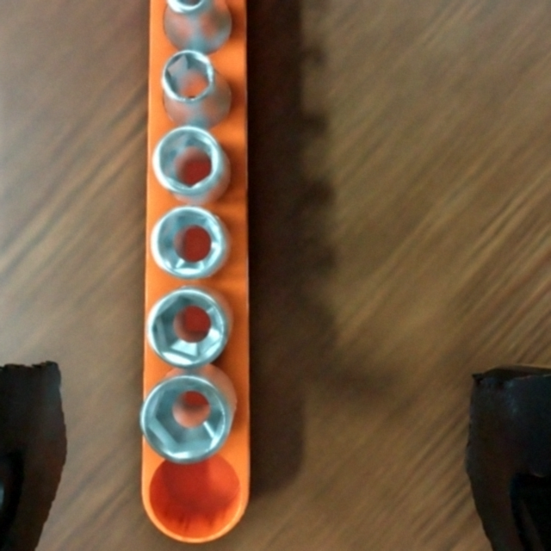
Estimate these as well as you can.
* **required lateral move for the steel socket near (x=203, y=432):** Left.
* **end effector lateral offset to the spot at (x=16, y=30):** 48 millimetres to the left.
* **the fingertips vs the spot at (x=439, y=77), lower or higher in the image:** Lower.
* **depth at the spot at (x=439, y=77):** 103 millimetres.
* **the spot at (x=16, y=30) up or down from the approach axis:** Up.
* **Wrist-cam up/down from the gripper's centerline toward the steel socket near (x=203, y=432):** Down.
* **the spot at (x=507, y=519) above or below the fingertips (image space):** Below.
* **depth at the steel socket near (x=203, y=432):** 87 millimetres.
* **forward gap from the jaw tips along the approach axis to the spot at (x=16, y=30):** 43 millimetres.
